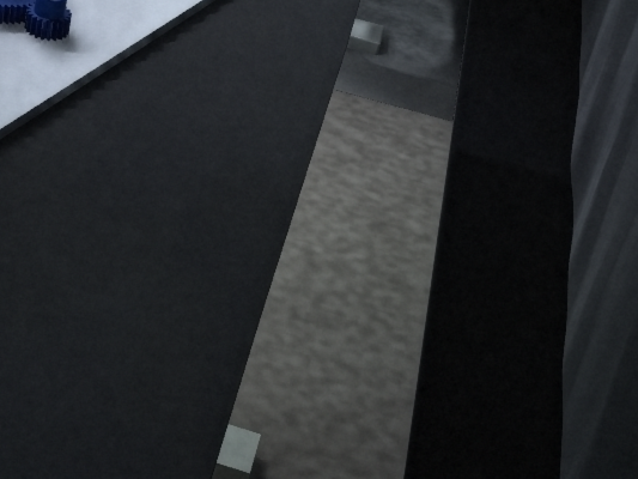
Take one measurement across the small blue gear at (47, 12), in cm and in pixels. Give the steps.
Real span ≈ 2.2 cm
Edge pixels: (26, 10), (71, 16)
Apparent span = √((71 − 26)² + (16 − 10)²) = 45 px
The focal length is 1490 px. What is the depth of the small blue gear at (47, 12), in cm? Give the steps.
Distance from the camera = focal length × real span ÷ apparent span = 1490 × 2.2 ÷ 45 = 72.8 cm
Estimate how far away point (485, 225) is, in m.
2.022
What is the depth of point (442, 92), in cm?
234.6
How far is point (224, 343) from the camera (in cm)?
57.6
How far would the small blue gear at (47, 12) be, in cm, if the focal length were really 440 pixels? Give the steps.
Distance from the camera = focal length × real span ÷ apparent span = 440 × 2.2 ÷ 45 = 21.5 cm
